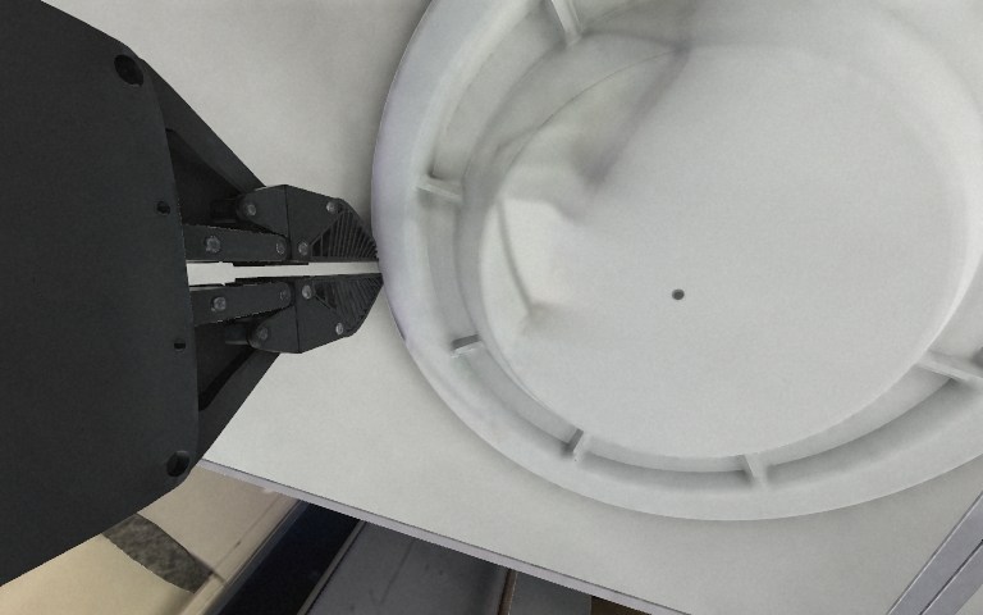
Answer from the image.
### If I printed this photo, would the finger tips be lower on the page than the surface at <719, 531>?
no

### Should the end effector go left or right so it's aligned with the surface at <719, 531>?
right

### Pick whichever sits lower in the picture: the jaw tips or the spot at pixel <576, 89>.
the jaw tips

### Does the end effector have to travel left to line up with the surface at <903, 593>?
no

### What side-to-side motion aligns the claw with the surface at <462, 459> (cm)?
right: 4.1 cm

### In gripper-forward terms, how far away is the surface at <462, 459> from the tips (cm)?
approximately 4.1 cm

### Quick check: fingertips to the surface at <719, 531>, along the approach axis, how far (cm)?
approximately 2.3 cm

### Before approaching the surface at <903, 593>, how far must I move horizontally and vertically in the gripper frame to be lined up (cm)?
right: 26.4 cm, down: 15.0 cm

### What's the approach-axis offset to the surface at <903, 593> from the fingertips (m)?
approximately 0.015 m

